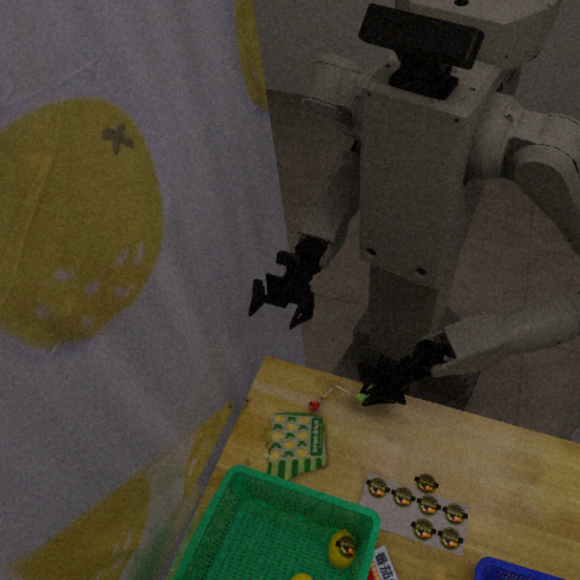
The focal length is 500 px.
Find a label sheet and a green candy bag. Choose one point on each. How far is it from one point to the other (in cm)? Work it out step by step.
Label sheet: at (431, 518), depth ≈ 111.0 cm
Green candy bag: at (288, 448), depth ≈ 119.4 cm
Difference in the image plane ≈ 35.9 cm
Depth difference = 119.4 − 111.0 = 8.4 cm
Total distance = √(difference in the image plane² + depth difference²) = √(35.9² + 8.4²) = 36.9 cm
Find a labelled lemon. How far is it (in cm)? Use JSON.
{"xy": [340, 552], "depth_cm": 101.1}
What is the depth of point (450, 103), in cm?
75.6
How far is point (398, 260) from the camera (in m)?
1.06
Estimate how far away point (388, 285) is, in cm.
124.4
